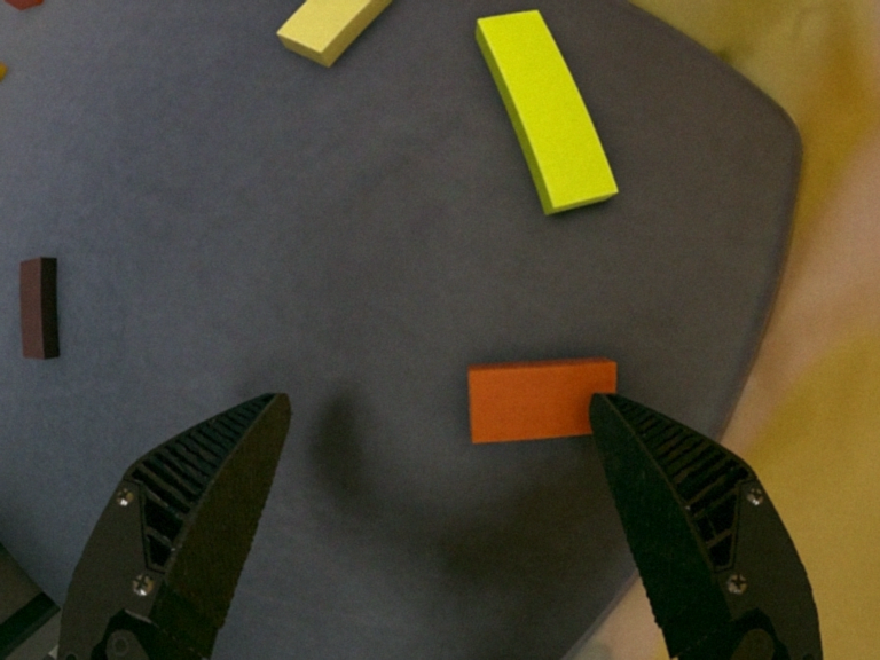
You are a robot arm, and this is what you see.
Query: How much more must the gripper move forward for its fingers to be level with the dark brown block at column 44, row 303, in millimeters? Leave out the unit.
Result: 27
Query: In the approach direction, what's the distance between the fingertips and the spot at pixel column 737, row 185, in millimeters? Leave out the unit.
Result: 56
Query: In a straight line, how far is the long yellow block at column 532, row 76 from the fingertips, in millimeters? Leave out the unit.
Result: 119
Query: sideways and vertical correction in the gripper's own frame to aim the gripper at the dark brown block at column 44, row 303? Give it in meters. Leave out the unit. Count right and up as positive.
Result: (-0.226, 0.017)
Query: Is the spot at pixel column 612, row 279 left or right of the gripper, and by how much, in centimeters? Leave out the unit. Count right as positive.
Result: 7.1
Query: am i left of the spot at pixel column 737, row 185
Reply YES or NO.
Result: YES.
